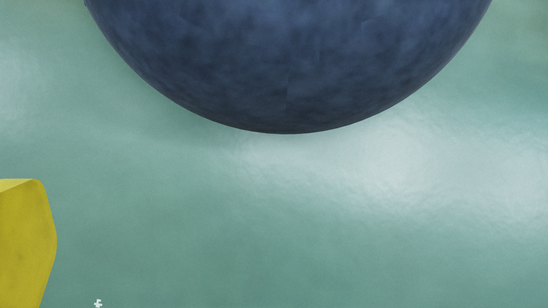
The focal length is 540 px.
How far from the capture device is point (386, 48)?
0.127 m

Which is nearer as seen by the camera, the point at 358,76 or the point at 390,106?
the point at 358,76

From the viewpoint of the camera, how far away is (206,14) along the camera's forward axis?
119 mm

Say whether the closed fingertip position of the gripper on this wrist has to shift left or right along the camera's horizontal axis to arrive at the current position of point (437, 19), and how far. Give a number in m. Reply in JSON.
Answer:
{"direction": "right", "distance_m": 0.032}

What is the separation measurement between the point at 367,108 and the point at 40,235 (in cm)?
9.3

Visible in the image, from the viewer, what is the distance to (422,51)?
134mm

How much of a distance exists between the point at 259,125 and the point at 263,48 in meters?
0.035

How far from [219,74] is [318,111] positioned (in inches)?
1.11

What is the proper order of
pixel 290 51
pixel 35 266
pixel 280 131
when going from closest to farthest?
pixel 35 266 → pixel 290 51 → pixel 280 131

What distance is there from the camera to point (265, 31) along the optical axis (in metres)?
0.119

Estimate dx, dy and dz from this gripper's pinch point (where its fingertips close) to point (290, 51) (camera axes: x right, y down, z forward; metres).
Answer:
(-0.002, -0.032, 0.034)

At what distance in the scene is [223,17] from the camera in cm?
11.8

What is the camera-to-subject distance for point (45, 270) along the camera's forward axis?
8.7 centimetres

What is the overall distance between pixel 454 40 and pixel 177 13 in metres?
0.071

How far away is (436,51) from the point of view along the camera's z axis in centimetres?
13.8

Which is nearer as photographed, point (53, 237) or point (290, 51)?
point (53, 237)

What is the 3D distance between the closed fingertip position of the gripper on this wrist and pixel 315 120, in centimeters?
6.3

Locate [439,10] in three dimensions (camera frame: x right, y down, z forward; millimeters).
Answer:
(38, -33, 126)

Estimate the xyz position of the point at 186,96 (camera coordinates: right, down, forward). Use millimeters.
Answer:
(-24, -16, 147)

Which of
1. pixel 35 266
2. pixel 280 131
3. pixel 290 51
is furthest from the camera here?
pixel 280 131

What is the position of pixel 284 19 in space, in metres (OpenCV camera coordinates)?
(0.002, -0.029, 0.117)

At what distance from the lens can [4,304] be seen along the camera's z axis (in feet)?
0.245

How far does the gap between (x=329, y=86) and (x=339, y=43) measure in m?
0.013

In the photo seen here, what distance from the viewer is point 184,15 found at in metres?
0.121

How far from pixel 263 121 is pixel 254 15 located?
3.8 cm

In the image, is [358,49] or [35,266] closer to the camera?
[35,266]
